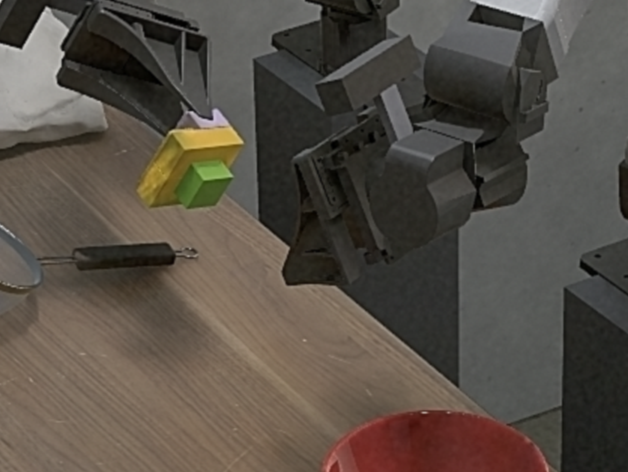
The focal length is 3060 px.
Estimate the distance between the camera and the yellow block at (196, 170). 2.35 m
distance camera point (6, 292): 2.45 m
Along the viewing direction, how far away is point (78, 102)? 2.74 m
